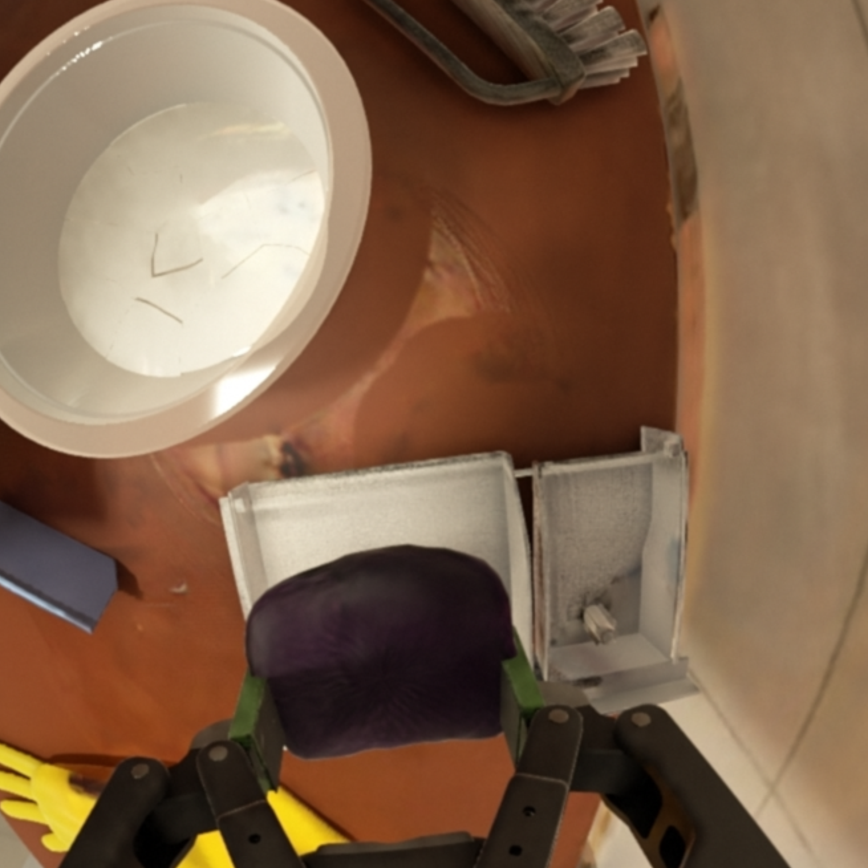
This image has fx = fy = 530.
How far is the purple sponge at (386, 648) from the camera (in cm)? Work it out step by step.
Actual size ≈ 7.2 cm
Opposite edges: (248, 665), (513, 633)
Apparent size = sqrt((513 - 248)^2 + (665 - 633)^2) = 267 px
Distance from the camera = focal length * actual size / apparent size = 530 * 7.2 / 267 = 14.3 cm
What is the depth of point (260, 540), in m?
0.212
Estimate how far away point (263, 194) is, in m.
0.156
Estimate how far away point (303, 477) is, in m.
0.203
